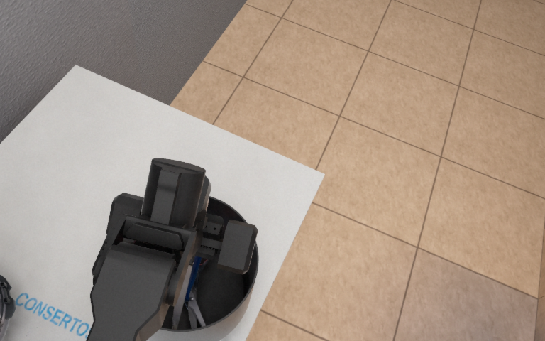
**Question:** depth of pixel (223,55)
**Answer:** 209 cm

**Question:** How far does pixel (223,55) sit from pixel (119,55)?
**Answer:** 77 cm

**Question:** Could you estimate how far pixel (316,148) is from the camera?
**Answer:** 188 cm

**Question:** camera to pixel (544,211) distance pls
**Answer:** 186 cm

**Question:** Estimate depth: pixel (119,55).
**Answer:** 138 cm

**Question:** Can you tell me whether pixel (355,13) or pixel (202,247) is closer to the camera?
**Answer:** Pixel (202,247)

